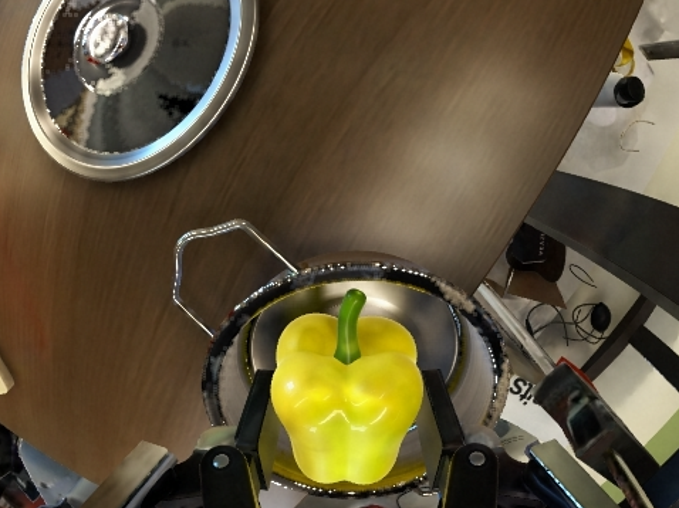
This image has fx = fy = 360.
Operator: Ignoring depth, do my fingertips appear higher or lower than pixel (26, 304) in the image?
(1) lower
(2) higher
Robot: 1
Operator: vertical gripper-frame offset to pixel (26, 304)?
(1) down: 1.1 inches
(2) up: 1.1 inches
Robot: 2
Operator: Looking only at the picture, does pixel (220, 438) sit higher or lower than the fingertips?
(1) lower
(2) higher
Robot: 1
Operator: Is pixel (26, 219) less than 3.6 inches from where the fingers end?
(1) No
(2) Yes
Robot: 1
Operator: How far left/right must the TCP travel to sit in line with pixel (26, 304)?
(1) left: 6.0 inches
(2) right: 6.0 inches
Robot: 1
